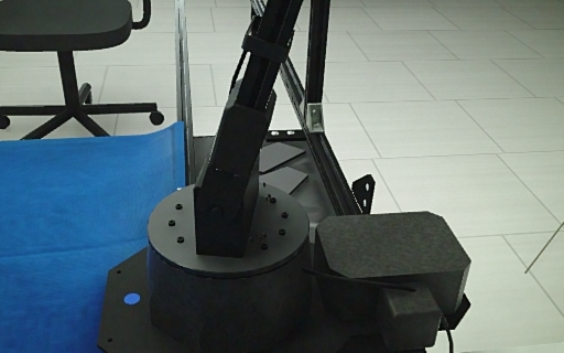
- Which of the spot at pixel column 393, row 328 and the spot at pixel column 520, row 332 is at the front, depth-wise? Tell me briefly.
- The spot at pixel column 393, row 328.
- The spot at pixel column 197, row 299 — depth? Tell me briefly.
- The depth is 41.5cm.
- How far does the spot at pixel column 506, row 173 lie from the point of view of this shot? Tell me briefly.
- Roughly 219.2cm.
